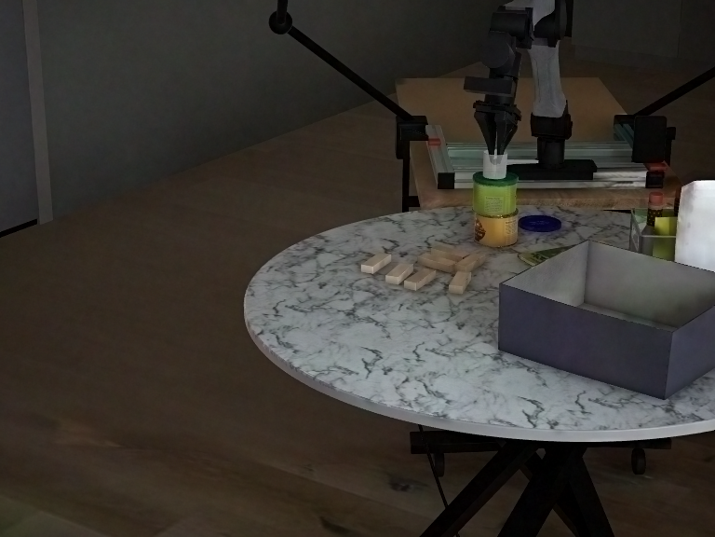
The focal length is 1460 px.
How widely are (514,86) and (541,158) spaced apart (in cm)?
56.7

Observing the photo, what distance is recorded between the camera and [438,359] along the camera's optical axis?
91.01 inches

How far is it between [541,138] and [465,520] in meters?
0.896

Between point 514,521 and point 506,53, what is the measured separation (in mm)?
846

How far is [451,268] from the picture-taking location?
2.676 metres

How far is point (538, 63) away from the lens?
3.043 m

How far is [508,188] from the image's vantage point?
2.769 m

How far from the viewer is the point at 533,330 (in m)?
2.281

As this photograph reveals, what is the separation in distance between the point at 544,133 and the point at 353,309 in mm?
871

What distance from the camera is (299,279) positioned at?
2643mm

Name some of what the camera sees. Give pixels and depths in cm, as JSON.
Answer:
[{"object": "can", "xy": [492, 195], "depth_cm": 276.7}, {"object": "tub", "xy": [489, 227], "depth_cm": 279.2}, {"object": "wooden block", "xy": [425, 260], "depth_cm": 270.3}, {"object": "blue lid", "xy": [538, 223], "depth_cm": 292.9}, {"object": "dark purple-grey box", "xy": [615, 325], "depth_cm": 217.9}, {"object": "white scoop", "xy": [497, 163], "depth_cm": 277.4}]

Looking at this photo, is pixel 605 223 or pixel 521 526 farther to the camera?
pixel 605 223

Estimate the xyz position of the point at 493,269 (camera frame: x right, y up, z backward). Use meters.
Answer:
(0.251, -0.003, -2.691)

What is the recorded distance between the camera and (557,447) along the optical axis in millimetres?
2624

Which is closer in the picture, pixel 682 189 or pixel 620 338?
pixel 620 338

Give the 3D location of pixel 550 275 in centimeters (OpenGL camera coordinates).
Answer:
(32.0, -1.2, -241.9)

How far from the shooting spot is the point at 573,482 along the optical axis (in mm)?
2673

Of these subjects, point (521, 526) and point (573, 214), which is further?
point (573, 214)
